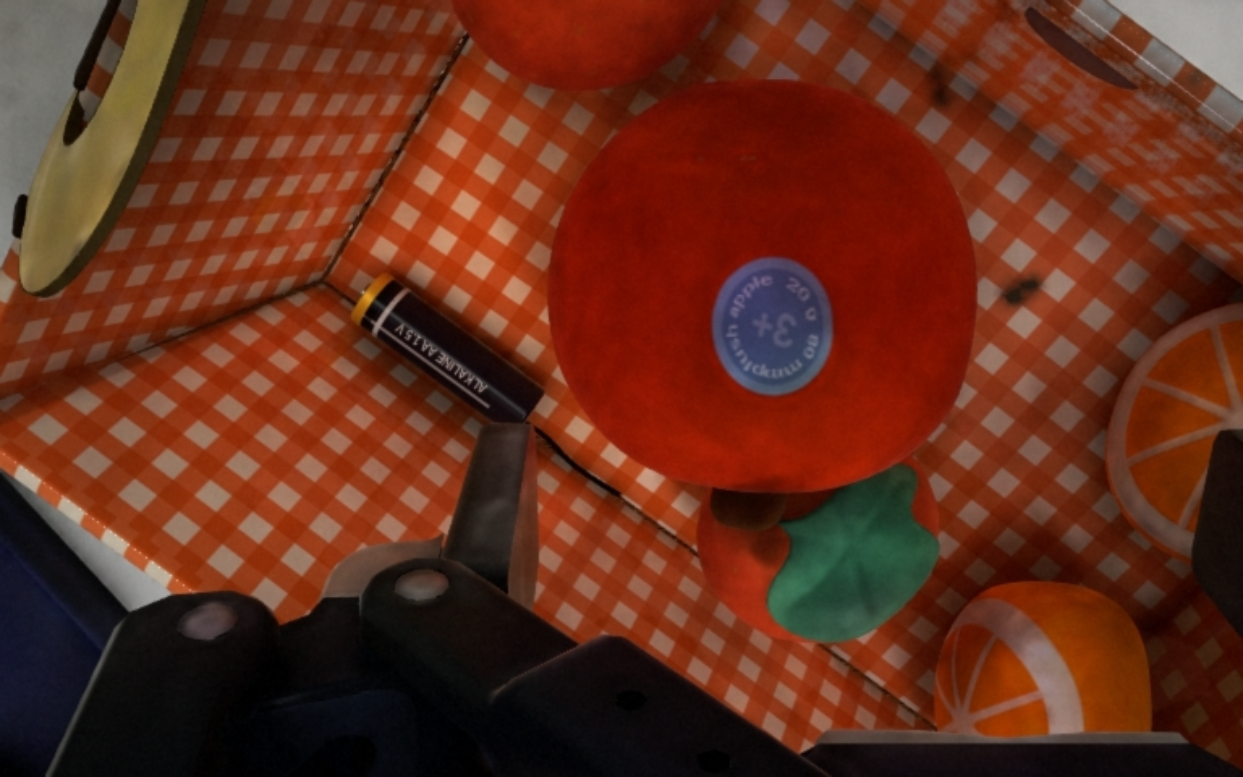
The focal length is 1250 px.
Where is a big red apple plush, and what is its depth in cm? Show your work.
Location: (750, 345)
Edges: (568, 386), (956, 193)
Span in pixels = √((956 - 568)² + (386 - 193)²) = 433 px
Actual span ≈ 8.0 cm
Distance from the camera = focal length × actual span / span in pixels = 1250 × 8.0 / 433 = 23.1 cm
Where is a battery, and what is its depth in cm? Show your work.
Location: (376, 301)
Edges: (362, 291), (531, 414)
Span in pixels = √((531 - 362)² + (414 - 291)²) = 209 px
Actual span ≈ 5.0 cm
Distance from the camera = focal length × actual span / span in pixels = 1250 × 5.0 / 209 = 29.9 cm
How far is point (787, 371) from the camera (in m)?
0.215
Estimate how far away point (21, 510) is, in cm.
35.8
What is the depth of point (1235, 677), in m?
0.266
